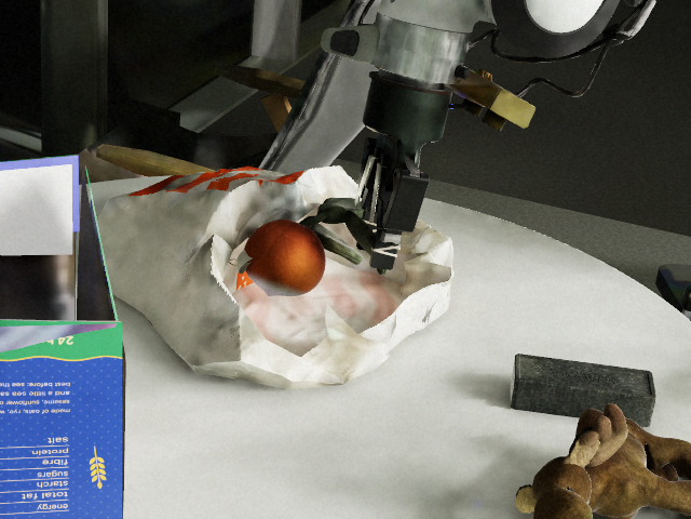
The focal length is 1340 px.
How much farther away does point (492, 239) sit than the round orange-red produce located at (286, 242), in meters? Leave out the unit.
0.28
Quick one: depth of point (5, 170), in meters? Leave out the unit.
1.04
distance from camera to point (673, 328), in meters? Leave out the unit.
1.36
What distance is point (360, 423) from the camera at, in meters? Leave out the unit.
1.16
